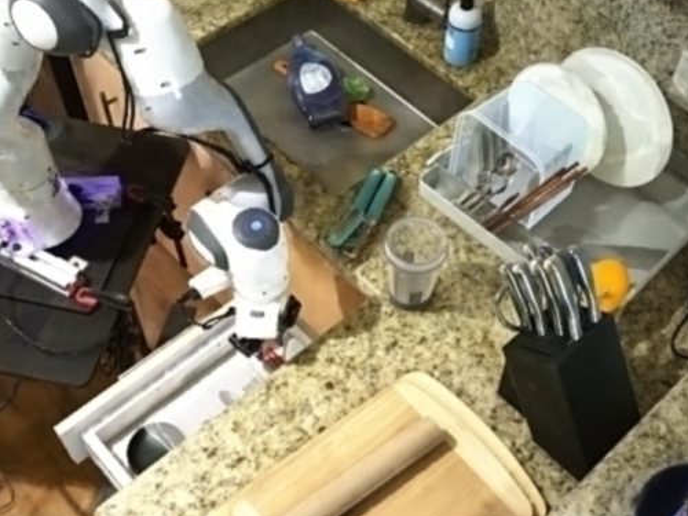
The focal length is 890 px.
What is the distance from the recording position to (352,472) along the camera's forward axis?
1.26 m

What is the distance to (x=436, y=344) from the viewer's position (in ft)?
4.81

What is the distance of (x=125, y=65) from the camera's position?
1.17 m

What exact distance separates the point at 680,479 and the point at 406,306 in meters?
0.51

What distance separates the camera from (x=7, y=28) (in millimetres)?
1230

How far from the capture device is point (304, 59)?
1997 mm

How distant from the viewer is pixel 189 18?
1935mm

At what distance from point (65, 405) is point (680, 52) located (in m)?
1.71

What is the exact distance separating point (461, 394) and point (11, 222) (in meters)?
0.85

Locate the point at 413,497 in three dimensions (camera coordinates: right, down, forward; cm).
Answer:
(10.1, 34.7, 127.9)

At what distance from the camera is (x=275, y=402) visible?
1403 millimetres

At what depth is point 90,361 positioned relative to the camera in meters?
1.58

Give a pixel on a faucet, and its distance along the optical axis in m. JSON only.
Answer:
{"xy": [417, 3], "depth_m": 1.872}

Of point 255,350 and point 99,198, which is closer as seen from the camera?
point 255,350

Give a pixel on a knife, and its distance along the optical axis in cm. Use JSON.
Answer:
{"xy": [577, 264], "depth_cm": 120.0}

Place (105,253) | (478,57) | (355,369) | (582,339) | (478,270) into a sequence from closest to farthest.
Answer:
(582,339), (355,369), (478,270), (105,253), (478,57)

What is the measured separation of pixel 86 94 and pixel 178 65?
118.1 centimetres

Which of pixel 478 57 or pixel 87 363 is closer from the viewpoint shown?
pixel 87 363

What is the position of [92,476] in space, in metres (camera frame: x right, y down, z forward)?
(-0.625, 0.545, 2.219)
